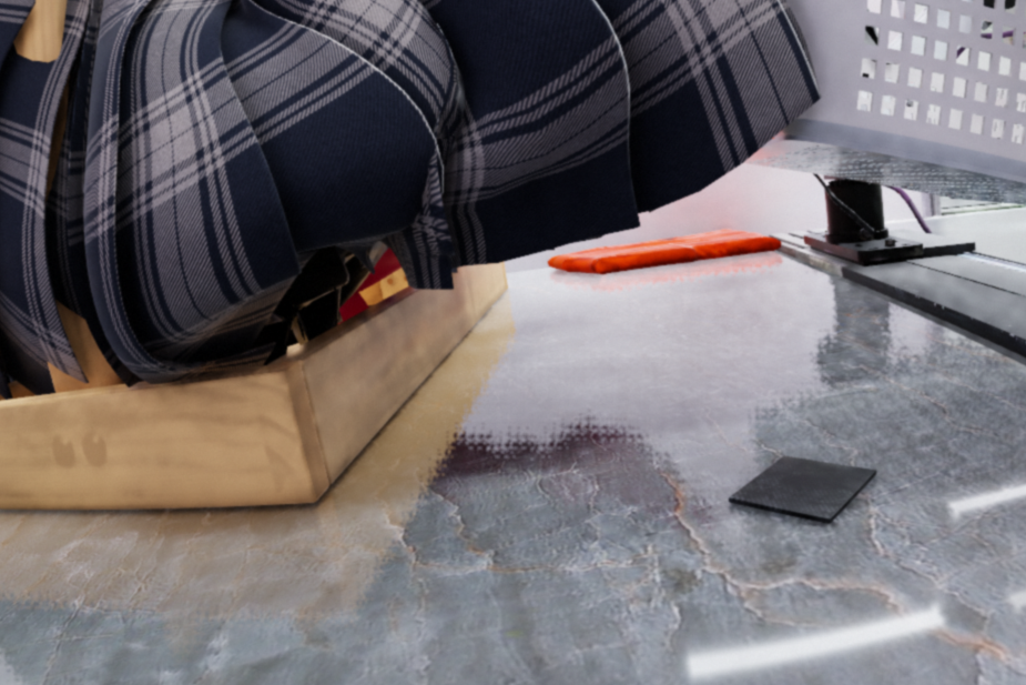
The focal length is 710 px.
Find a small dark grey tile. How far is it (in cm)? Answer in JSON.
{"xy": [823, 489], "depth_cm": 21.0}
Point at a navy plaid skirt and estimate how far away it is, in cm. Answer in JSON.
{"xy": [609, 3], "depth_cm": 21.6}
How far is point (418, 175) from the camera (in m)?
0.215
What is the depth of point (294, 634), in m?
0.173
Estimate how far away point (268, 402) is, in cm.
25.4
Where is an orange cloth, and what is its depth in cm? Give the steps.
Location: (617, 254)
Endpoints: (554, 267), (768, 236)
Size in the image = sqrt((768 - 554)^2 + (267 - 236)^2) = 216 px
True size ≈ 27.2 cm
Depth = focal length * true size / size in the image = 710 * 27.2 / 216 = 89.4 cm
